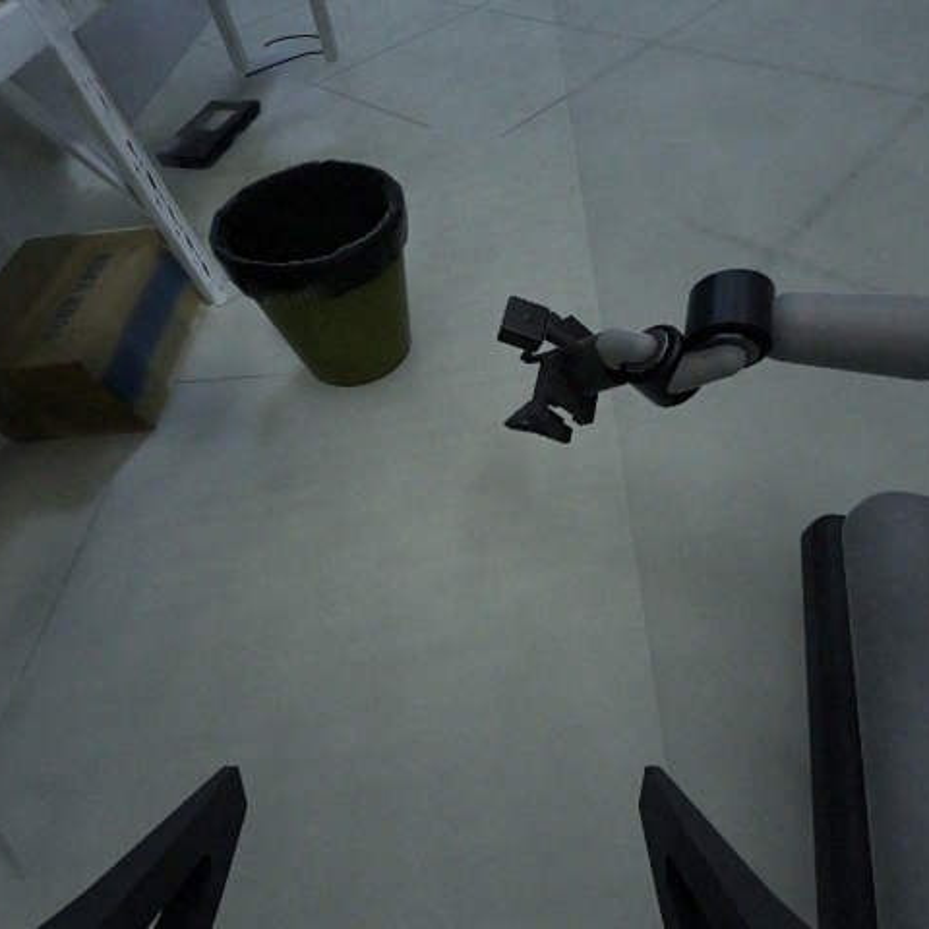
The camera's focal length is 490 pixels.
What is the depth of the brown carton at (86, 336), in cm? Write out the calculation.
Real size ≈ 44.9 cm
Edge pixels: (5, 437), (166, 240)
Size in the image = √((166 − 5)² + (437 − 240)²) = 254 px
Depth = focal length × real size / size in the image = 490 × 44.9 / 254 = 86.6 cm
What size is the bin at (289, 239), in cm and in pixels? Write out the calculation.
Real size ≈ 26.0 cm
Edge pixels: (226, 276), (406, 270)
Size in the image = √((406 − 226)² + (276 − 270)²) = 180 px
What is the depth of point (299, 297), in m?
0.67
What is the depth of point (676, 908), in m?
0.09
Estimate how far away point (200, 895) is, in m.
0.09
